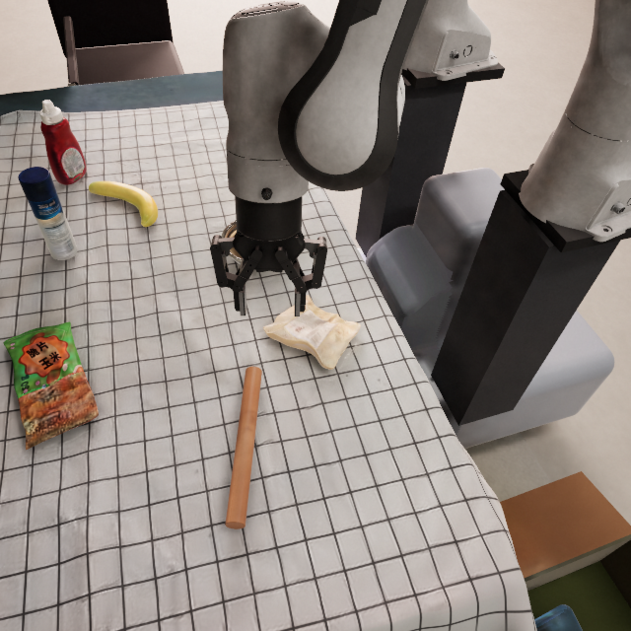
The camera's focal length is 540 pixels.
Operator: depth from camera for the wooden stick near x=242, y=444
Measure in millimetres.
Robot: 748 mm
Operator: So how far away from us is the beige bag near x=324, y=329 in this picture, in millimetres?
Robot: 883 mm
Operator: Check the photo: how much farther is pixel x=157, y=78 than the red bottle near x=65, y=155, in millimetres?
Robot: 373 mm
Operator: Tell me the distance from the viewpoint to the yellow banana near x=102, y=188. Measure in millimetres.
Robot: 1103 mm
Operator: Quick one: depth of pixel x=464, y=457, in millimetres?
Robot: 782 mm
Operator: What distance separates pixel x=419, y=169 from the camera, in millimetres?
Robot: 1273 mm
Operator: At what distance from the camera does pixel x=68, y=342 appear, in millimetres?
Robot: 851 mm
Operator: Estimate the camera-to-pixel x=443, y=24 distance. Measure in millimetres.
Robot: 1032 mm
